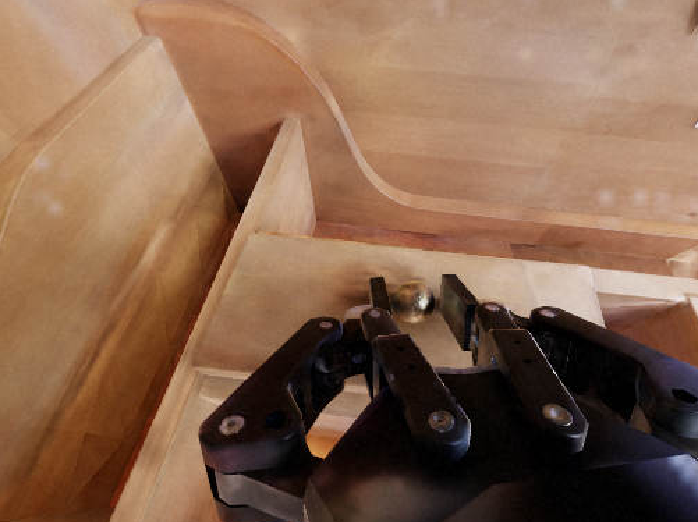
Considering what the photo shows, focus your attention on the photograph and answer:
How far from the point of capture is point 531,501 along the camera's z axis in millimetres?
38

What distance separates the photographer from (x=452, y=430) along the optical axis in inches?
2.72

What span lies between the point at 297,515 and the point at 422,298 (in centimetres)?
10.4

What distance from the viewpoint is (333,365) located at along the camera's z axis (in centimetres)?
12.2

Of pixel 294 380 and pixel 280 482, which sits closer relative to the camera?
pixel 280 482

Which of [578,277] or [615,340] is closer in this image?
[615,340]

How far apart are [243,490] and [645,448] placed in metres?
0.09

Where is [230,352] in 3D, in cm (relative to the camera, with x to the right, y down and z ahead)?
(-5.7, 4.5, 16.7)

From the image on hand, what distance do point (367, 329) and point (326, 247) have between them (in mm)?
92

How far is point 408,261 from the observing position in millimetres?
193

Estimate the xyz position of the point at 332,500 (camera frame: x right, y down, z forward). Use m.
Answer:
(-0.003, 0.045, 0.064)

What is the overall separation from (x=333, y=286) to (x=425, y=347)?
5.8cm

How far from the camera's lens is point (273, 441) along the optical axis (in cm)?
7.5

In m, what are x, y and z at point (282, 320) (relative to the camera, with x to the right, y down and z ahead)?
(-0.034, 0.031, 0.175)

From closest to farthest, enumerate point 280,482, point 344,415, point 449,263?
point 280,482 → point 344,415 → point 449,263

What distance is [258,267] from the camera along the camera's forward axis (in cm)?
19.3

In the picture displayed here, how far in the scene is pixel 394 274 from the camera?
188 mm

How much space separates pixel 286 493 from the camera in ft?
0.24

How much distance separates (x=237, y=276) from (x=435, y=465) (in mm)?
150

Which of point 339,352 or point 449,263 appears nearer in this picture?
point 339,352

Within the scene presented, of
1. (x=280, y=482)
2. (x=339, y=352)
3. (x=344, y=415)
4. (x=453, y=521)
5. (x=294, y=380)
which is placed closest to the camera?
(x=453, y=521)

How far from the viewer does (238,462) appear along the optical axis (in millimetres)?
76

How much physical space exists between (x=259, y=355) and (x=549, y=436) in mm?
130
